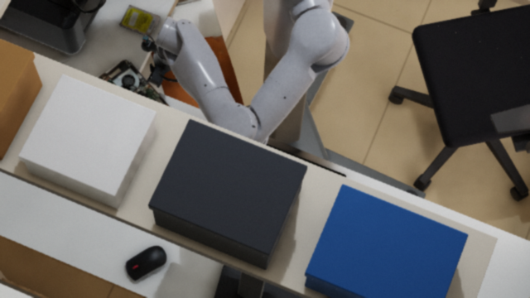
The storage box at pixel (196, 188) width? (Unit: cm) Round it.
25 cm
For my lab report, what is the width of the hard disk at pixel (136, 20)? (Unit: cm) Round it.
10 cm
What depth would a depth sensor at the camera report for the hard disk at pixel (136, 20)? (Unit: cm) Round it.
311 cm
Which object has the greater depth, the storage box at pixel (196, 188) or the black computer mouse at pixel (155, 256)?
The black computer mouse
Determine whether the black computer mouse at pixel (155, 256) is narrower than 8.1 cm. Return a boolean.
True
